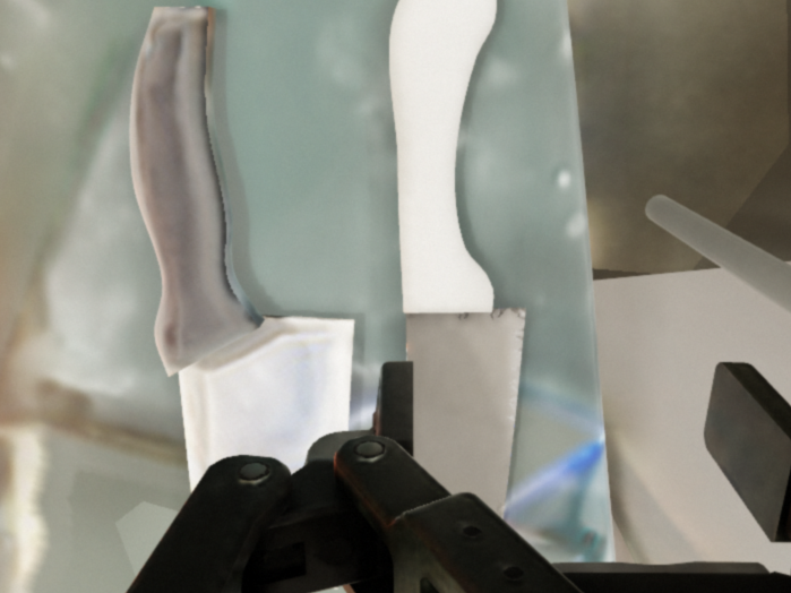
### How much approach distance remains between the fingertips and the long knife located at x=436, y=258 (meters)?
0.123 meters

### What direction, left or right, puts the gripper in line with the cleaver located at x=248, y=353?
left

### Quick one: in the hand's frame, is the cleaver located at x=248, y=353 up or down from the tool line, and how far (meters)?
down by 0.049 meters

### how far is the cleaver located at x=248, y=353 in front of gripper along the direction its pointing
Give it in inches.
5.1 inches

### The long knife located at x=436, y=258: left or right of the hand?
left

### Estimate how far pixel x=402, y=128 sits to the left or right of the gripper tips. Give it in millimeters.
left by 38 millimeters

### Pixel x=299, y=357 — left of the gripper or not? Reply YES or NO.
YES

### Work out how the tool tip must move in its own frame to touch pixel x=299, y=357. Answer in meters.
left by 0.083 meters, down by 0.050 meters, forward by 0.130 meters

